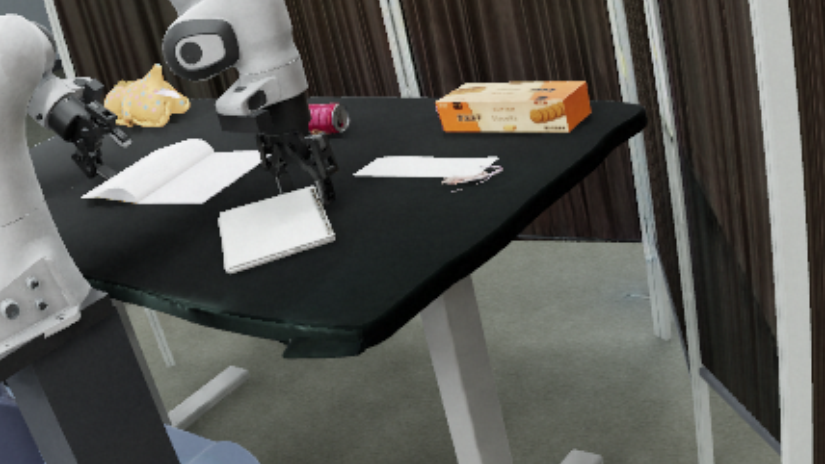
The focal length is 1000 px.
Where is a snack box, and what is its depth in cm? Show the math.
Pixel: (486, 110)
Edge pixels: (435, 106), (589, 106)
Apparent size = 589 − 435 = 154 px
Real size ≈ 24.3 cm
Distance = focal length × real size / apparent size = 1000 × 24.3 / 154 = 157.8 cm
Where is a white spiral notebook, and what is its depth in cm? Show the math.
Pixel: (309, 222)
Edge pixels: (221, 244), (325, 213)
Apparent size = √((325 − 221)² + (244 − 213)²) = 109 px
Real size ≈ 14.9 cm
Distance = focal length × real size / apparent size = 1000 × 14.9 / 109 = 136.7 cm
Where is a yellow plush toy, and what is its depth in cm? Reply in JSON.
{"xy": [147, 99], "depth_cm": 201.4}
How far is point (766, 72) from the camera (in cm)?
53.7
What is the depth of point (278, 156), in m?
1.412
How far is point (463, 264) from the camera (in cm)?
116.7
